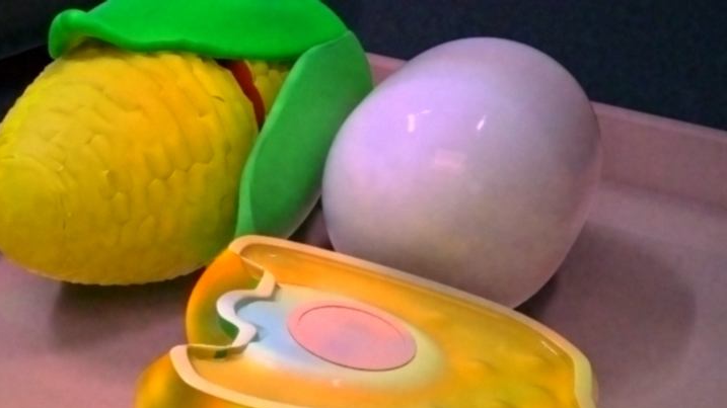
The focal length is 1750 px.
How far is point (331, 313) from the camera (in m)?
0.230
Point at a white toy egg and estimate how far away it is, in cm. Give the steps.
Pixel: (482, 116)
Opposite edges: (344, 120), (592, 200)
Size in the image = √((592 - 344)² + (200 - 120)²) = 261 px
Real size ≈ 3.9 cm
Distance from the camera = focal length · real size / size in the image = 1750 · 3.9 / 261 = 26.1 cm
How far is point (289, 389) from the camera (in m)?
0.214
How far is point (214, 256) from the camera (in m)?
0.276
